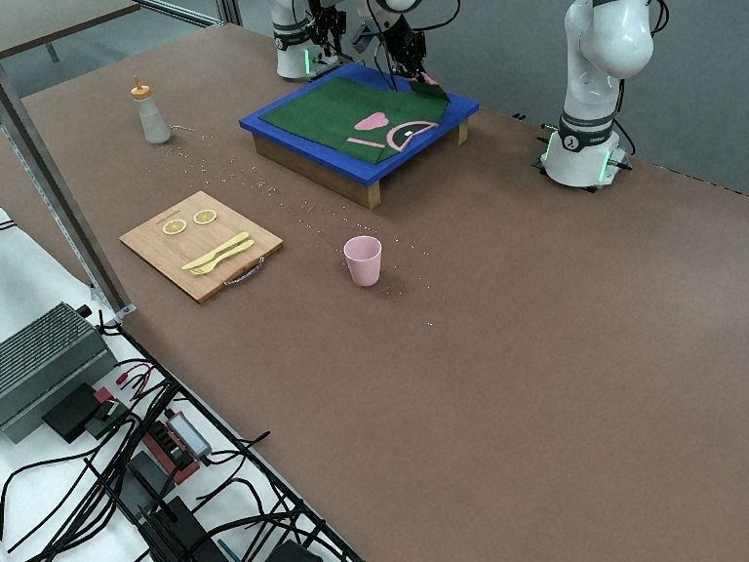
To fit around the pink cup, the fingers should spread 7 centimeters.
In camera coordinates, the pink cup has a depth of 118 centimeters.
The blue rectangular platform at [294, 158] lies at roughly 146 centimeters from the camera.
